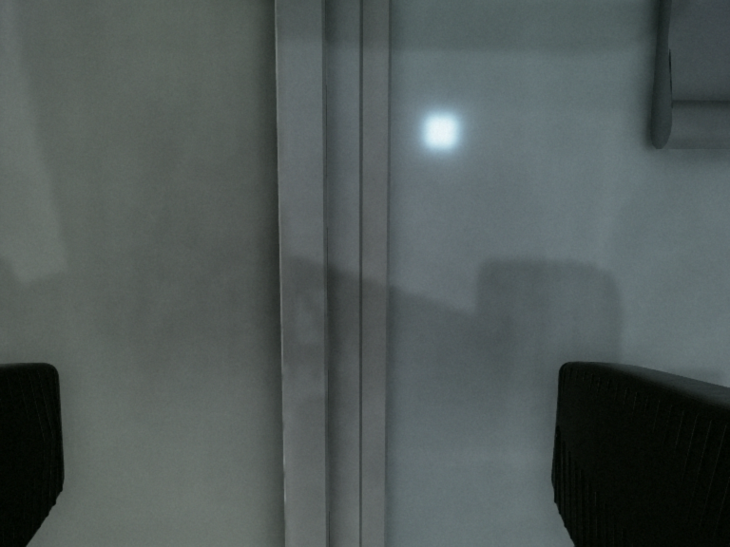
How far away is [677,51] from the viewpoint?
0.10 metres

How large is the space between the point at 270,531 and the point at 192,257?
55 mm

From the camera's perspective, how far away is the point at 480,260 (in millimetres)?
104

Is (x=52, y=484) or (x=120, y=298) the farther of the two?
(x=120, y=298)

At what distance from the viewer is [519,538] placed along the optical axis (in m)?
0.11

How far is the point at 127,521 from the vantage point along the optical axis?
0.399 feet

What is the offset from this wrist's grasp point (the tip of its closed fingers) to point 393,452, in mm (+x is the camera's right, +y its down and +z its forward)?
(13, 9, 14)

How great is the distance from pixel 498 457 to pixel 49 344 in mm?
83

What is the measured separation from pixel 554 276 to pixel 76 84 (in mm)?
87

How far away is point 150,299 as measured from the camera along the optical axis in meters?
0.11

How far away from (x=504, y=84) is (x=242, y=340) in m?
0.06

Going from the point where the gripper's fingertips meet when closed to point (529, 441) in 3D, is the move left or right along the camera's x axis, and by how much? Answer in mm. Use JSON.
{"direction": "right", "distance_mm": 37}

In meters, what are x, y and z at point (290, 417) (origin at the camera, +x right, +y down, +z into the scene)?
(-0.012, 0.023, 0.103)

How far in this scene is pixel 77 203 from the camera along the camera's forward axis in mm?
111

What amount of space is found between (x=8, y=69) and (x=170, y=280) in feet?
0.15

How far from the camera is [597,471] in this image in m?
0.08

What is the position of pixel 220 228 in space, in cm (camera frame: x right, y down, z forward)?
(-2.6, -0.8, 11.2)

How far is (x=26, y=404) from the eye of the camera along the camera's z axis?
0.09 m

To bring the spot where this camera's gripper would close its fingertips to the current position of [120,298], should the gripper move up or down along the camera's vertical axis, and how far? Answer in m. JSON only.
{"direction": "up", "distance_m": 0.018}

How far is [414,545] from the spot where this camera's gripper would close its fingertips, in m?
0.04

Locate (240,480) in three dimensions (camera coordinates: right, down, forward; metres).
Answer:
(-0.024, 0.039, 0.120)

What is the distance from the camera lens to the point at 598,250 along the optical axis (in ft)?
0.34

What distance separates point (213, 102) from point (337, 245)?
34mm
